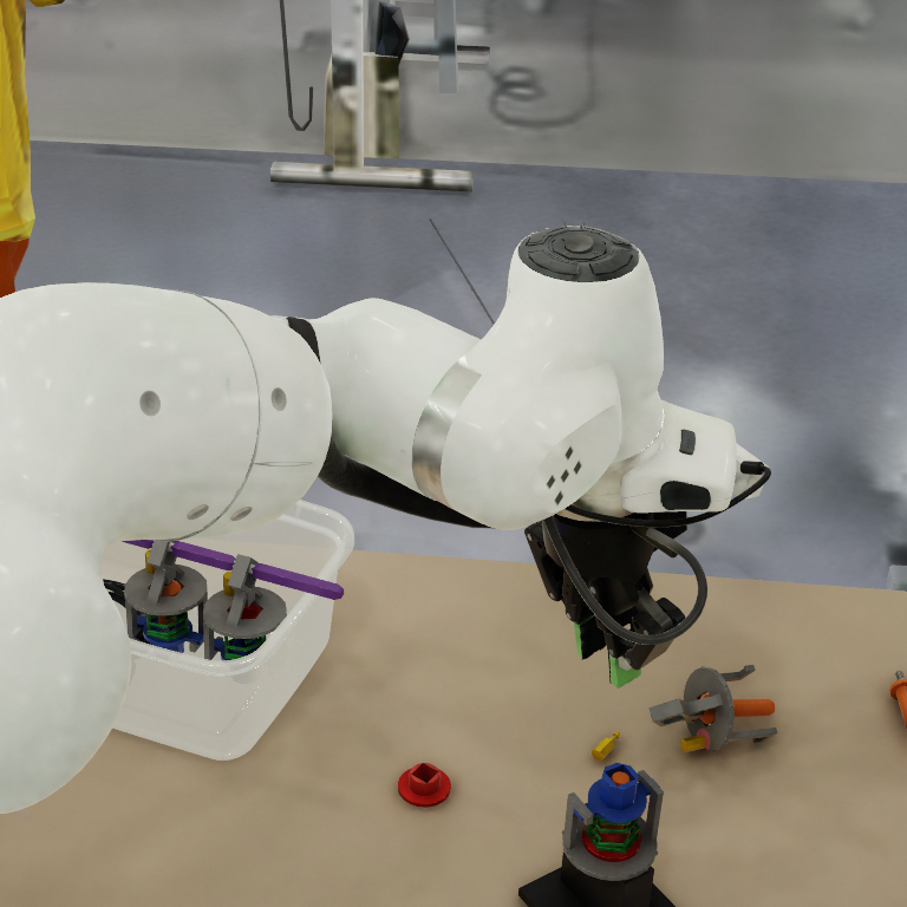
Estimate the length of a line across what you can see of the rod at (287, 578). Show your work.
Physical size ~ 7.7 cm
Edges: (249, 568), (343, 594)
Size in the image = sqrt((343 - 249)**2 + (594 - 568)**2) = 98 px
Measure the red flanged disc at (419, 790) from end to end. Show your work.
Physical size ~ 3.4 cm
Edges: (408, 802), (440, 770)
Size in the image = sqrt((440 - 408)**2 + (802 - 770)**2) = 45 px
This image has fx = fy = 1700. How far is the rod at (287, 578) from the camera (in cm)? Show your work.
Depth = focal length * physical size / size in the image = 1700 * 7.7 / 98 = 133.6 cm
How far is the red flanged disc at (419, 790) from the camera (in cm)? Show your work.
Depth = focal length * physical size / size in the image = 1700 * 3.4 / 45 = 128.4 cm
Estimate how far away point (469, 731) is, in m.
1.331
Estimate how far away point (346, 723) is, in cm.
133.3
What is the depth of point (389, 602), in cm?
145.9
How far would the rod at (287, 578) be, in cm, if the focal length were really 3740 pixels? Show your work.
Depth = focal length * physical size / size in the image = 3740 * 7.7 / 98 = 293.9 cm
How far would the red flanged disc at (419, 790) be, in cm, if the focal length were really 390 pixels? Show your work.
Depth = focal length * physical size / size in the image = 390 * 3.4 / 45 = 29.5 cm
